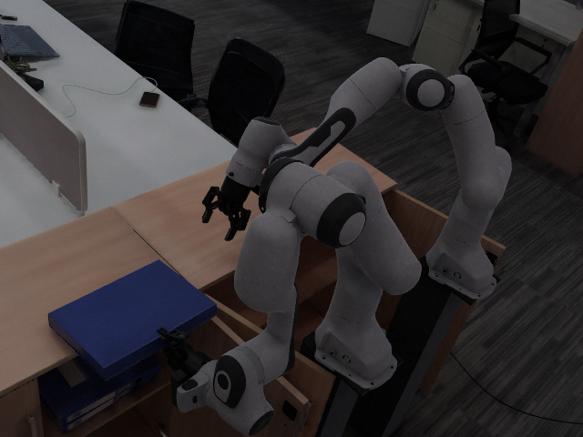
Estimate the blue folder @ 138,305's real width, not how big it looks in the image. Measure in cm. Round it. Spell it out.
thirty-two centimetres
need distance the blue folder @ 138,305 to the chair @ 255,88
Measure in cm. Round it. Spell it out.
one hundred fifty-three centimetres
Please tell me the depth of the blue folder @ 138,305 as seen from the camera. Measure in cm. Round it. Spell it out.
one hundred fifty-five centimetres
